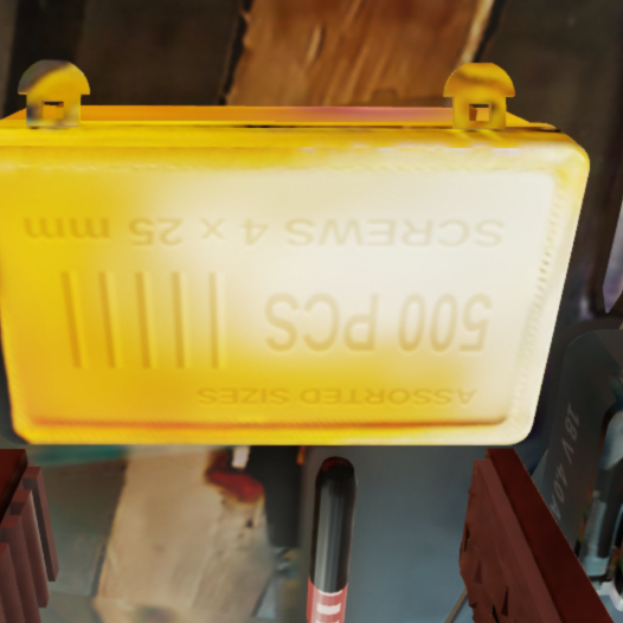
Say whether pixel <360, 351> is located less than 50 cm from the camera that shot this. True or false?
true
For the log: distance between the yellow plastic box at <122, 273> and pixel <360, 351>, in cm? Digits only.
7.6
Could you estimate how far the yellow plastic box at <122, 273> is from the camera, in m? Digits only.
0.179
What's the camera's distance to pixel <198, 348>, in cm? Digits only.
19.5
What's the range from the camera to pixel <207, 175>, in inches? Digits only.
6.5
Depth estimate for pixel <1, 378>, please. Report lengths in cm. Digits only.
19.5
